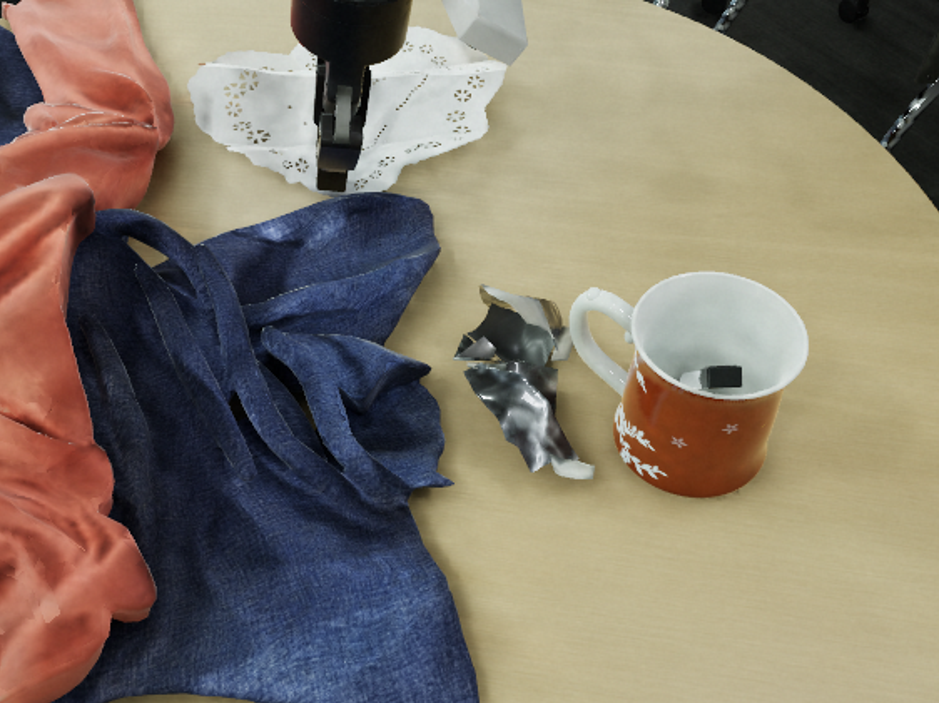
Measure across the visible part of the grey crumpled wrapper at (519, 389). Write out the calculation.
True size ≈ 11.2 cm
Endpoints: (502, 290), (534, 472)
Size in the image = √((534 − 502)² + (472 − 290)²) = 185 px
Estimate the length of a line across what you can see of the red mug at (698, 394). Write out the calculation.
True size ≈ 12.6 cm
Endpoints: (680, 275), (714, 497)
Size in the image = √((714 − 680)² + (497 − 275)²) = 225 px
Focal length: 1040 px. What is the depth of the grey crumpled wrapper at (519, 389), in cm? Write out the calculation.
Distance from the camera = focal length × true size / size in the image = 1040 × 11.2 / 185 = 63.0 cm
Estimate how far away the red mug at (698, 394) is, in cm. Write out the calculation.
Distance from the camera = focal length × true size / size in the image = 1040 × 12.6 / 225 = 58.2 cm
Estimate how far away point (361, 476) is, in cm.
57.3
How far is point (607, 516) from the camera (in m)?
0.582
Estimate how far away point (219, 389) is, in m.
0.582
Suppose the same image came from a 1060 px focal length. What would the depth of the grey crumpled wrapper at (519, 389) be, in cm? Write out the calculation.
Distance from the camera = focal length × true size / size in the image = 1060 × 11.2 / 185 = 64.2 cm
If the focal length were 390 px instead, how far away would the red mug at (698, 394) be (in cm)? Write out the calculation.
Distance from the camera = focal length × true size / size in the image = 390 × 12.6 / 225 = 21.8 cm
